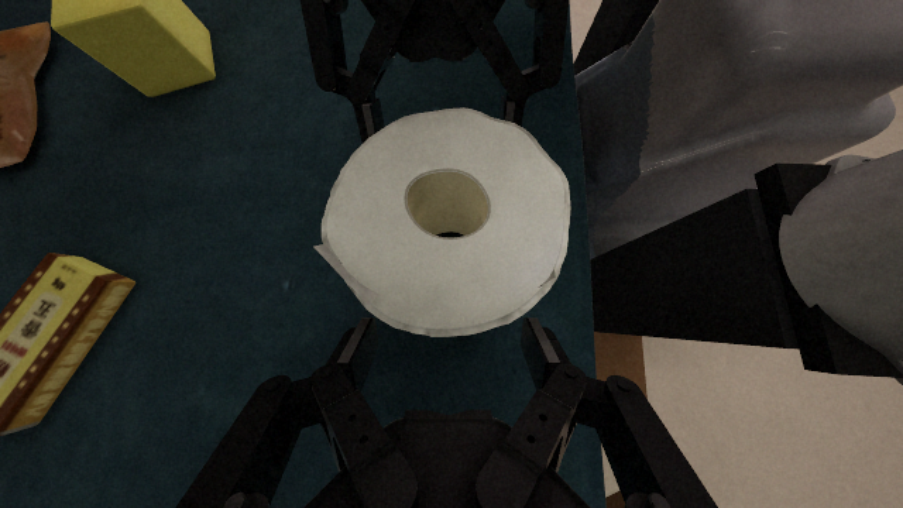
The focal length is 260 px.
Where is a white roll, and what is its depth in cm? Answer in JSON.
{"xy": [419, 192], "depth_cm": 15.2}
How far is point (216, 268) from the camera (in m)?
0.231
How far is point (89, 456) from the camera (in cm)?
19.7
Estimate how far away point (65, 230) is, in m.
0.243
